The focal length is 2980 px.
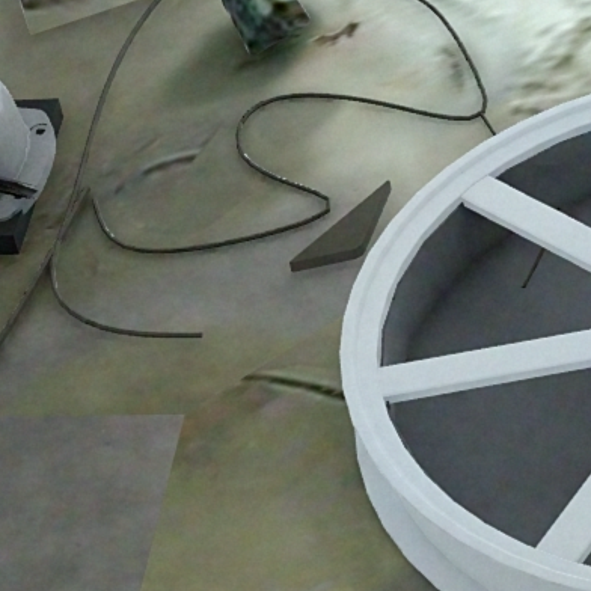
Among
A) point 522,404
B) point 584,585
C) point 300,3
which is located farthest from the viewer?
point 300,3

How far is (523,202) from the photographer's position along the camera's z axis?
2.168 metres

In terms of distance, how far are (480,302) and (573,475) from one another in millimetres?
198

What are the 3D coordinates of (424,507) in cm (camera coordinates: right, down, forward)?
(8.4, 13.8, 194.3)

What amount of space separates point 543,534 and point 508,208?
27.5cm

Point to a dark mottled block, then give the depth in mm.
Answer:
(260, 8), 2449 mm

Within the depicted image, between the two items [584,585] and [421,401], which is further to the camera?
[421,401]

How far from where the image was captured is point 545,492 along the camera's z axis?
80.12 inches

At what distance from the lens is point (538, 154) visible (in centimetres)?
221.4

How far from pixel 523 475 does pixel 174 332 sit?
1.024ft

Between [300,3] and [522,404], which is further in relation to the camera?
[300,3]

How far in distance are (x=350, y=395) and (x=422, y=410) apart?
97mm

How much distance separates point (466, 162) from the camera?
7.226 feet

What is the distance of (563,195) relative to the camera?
7.382ft

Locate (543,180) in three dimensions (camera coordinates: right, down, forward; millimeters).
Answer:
(185, -86, 2231)

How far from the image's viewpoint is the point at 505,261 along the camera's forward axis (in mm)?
2220

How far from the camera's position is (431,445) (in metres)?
2.087

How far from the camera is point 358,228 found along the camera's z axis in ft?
7.426
